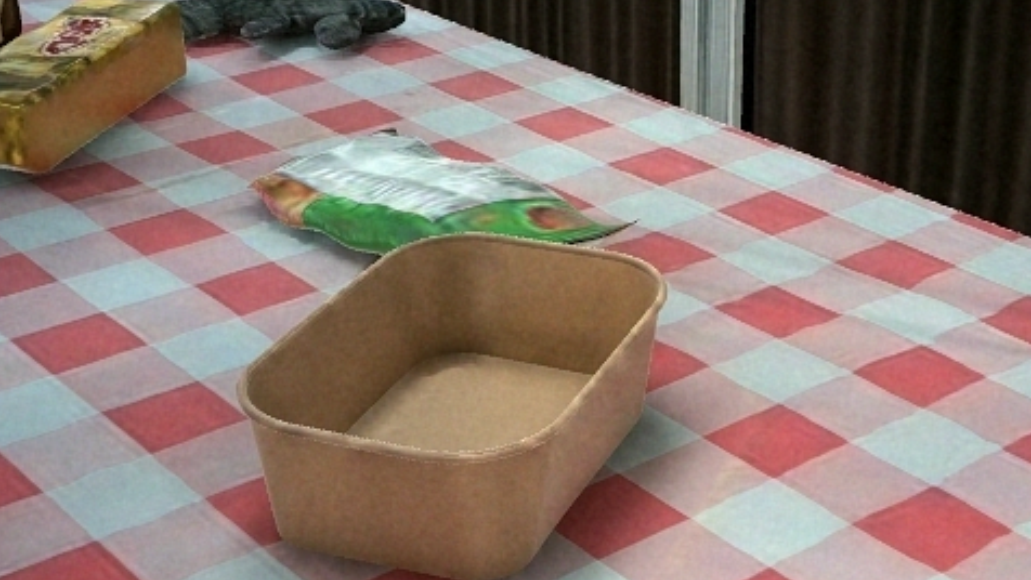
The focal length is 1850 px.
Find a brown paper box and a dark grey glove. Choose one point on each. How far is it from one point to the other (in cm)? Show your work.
Brown paper box: pixel (427, 381), depth ≈ 72.6 cm
Dark grey glove: pixel (336, 14), depth ≈ 110.6 cm
Difference across the image ≈ 23.4 cm
Depth difference = 110.6 - 72.6 = 38.0 cm
Total distance = √(difference across the image² + depth difference²) = √(23.4² + 38.0²) = 44.6 cm
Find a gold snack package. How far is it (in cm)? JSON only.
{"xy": [20, 124], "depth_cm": 89.3}
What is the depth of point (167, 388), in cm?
72.6
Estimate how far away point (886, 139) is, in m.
1.141
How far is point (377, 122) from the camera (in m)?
1.000
